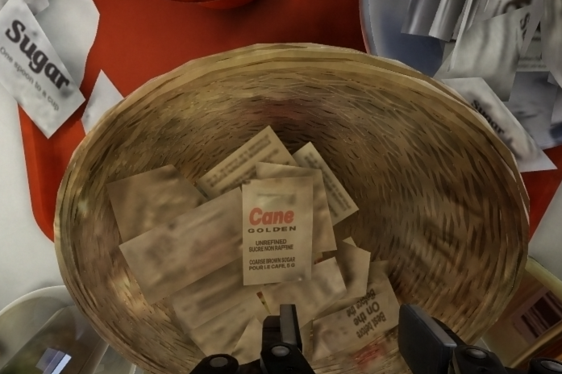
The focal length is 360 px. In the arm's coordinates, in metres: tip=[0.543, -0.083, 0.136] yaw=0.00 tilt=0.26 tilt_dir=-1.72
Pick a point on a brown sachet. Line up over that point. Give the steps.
Brown sachet: at (189, 254)
Spot straight below the gripper: (326, 251)
Gap right in the picture: about -0.080 m
Gap up in the picture: about 0.002 m
Picture right, in the arm's axes = (cos(yaw), sin(yaw)) = (cos(0.00), sin(0.00)) = (1.000, 0.000)
Picture up, in the arm's axes = (-sin(yaw), cos(yaw)) = (0.000, 1.000)
Move = gap right * picture right + gap up * picture up = -0.080 * (1.000, 0.000) + 0.002 * (0.000, 1.000) = (-0.080, 0.002) m
Goal = tip + move = (0.543, -0.083) + (-0.080, 0.002) = (0.463, -0.081) m
Length of the move = sqrt((-0.080)^2 + 0.002^2) = 0.080 m
Lined up to begin with (within 0.02 m)? 0.080 >= 0.02, so no
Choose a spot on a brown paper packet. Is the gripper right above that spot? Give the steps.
Brown paper packet: at (275, 253)
Spot straight below the gripper: (326, 251)
Gap right in the picture: about -0.030 m
Gap up in the picture: about 0.003 m
Picture right, in the arm's axes = (cos(yaw), sin(yaw)) = (cos(0.00), sin(0.00)) = (1.000, 0.000)
Picture up, in the arm's axes = (-sin(yaw), cos(yaw)) = (0.000, 1.000)
Move = gap right * picture right + gap up * picture up = -0.030 * (1.000, 0.000) + 0.003 * (0.000, 1.000) = (-0.030, 0.003) m
Goal = tip + move = (0.543, -0.083) + (-0.030, 0.003) = (0.513, -0.080) m
Length of the move = sqrt((-0.030)^2 + 0.003^2) = 0.030 m
Lined up (within 0.02 m)? 0.030 >= 0.02, so no
